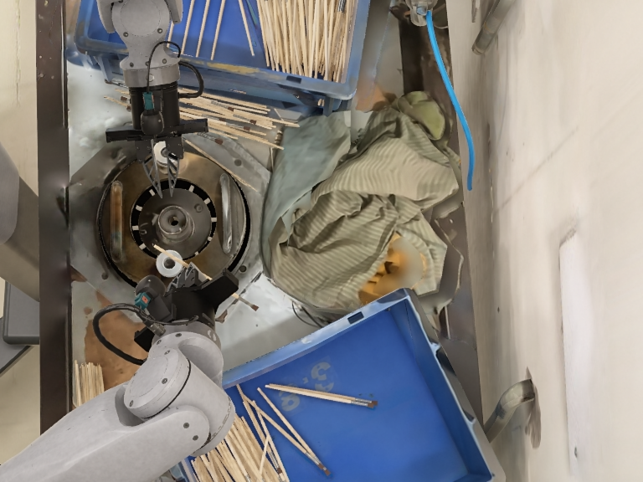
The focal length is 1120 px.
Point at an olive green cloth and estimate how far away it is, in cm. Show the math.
Position in the image: (420, 113)
Opposite edges: (405, 94), (444, 131)
Size in pixels = √((444 - 405)² + (131 - 94)²) = 54 px
Real size ≈ 8.6 cm
Distance from the camera = focal length × real size / size in pixels = 1120 × 8.6 / 54 = 178.4 cm
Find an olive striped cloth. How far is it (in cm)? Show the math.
Position in the image: (372, 215)
Opposite edges: (309, 307), (448, 159)
Size in pixels = √((448 - 309)² + (307 - 159)²) = 203 px
Real size ≈ 31.4 cm
Distance from the camera = focal length × real size / size in pixels = 1120 × 31.4 / 203 = 173.2 cm
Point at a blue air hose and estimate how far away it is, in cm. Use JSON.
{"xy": [444, 77], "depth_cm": 164.8}
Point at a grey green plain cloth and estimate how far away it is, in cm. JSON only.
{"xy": [306, 163], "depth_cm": 171.8}
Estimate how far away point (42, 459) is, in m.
1.117
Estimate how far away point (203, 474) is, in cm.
162.4
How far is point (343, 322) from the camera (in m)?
1.571
